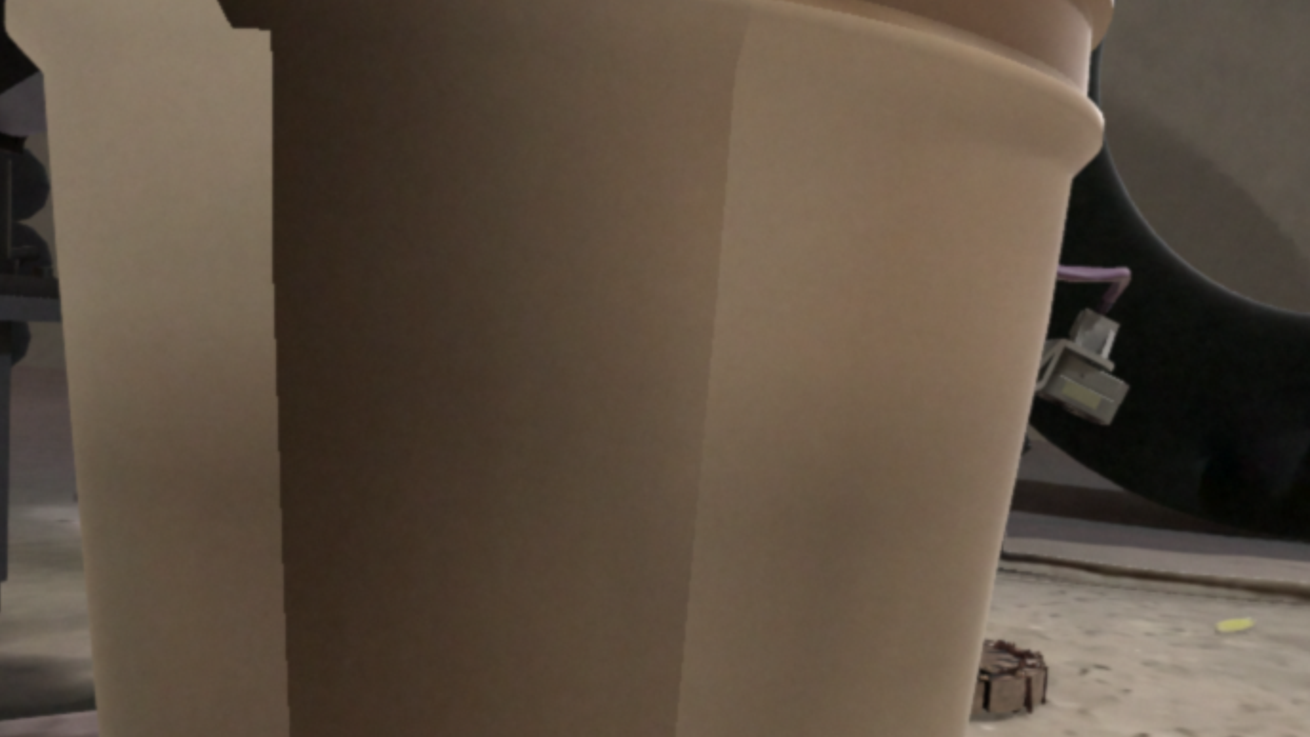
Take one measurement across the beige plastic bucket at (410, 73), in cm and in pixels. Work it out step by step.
Actual size: about 19.1 cm
Opposite edges: (74, 465), (1018, 465)
Size in pixels = 1018 - 74 = 944 px
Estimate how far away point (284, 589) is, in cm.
23.8
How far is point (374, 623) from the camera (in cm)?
23.6
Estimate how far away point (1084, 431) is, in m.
1.470
